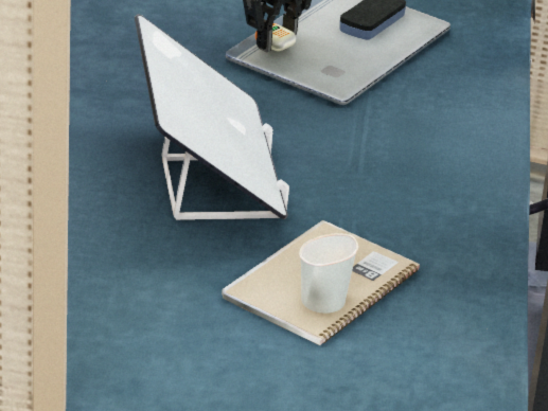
<question>How far does the brown notebook at 264,295 lie from the point of view of this shot, in metres? No need to be exact.</question>
<answer>2.6 m</answer>
<question>Depth to the white board at 191,91, please. I need it in metres. No need to be exact.</question>
<answer>2.8 m</answer>
<question>I want to know how far the brown notebook at 264,295 is from the spot at pixel 269,90. I need it in metres. No need to be exact.</question>
<answer>0.5 m</answer>
<question>Give me the range from the camera to the white stand at 182,216. I need it in metres. No need to be exact.</question>
<answer>2.7 m</answer>
